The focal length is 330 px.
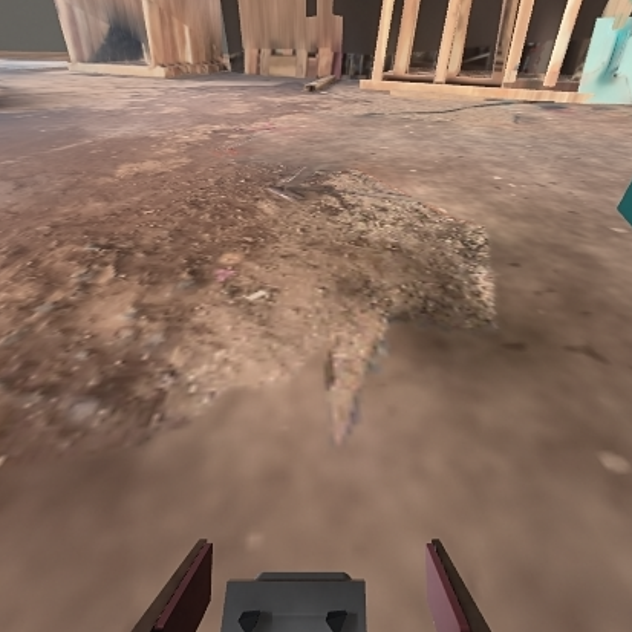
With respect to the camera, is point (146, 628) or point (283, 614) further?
point (146, 628)

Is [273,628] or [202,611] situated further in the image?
[202,611]

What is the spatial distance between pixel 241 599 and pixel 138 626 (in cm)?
7.3

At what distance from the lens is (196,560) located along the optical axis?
14.3cm

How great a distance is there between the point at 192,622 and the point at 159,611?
24 millimetres

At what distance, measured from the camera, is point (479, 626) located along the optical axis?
0.344 ft

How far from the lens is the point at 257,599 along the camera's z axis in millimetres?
68

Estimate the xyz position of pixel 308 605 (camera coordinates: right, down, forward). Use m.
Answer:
(-0.001, 0.056, 0.067)

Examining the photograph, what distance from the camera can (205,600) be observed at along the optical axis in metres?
0.147

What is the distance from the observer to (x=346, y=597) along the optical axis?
0.067 meters

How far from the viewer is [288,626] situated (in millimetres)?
66

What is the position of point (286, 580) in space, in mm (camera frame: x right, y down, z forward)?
(-5, 53, 69)

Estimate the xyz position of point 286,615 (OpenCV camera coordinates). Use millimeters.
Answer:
(-5, 57, 67)

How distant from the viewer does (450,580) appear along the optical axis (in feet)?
0.406

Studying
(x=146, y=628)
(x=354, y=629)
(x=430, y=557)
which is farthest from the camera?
(x=430, y=557)

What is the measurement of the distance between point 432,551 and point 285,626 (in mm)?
101

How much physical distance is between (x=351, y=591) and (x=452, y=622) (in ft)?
0.253

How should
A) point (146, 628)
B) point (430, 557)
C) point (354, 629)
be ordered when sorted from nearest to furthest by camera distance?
1. point (354, 629)
2. point (146, 628)
3. point (430, 557)

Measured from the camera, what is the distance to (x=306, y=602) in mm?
67

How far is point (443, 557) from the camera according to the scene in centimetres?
13.6

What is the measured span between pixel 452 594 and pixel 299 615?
0.084 metres
